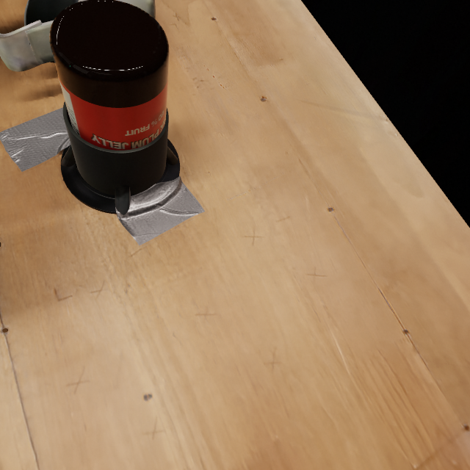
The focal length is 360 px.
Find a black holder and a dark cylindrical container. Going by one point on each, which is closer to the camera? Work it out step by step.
Black holder: pixel (138, 167), depth ≈ 28.5 cm
Dark cylindrical container: pixel (105, 66), depth ≈ 20.7 cm
Compare the depths: 20.7 < 28.5
Closer: dark cylindrical container
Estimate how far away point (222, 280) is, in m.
0.311
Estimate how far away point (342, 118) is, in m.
0.429
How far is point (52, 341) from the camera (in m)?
0.263
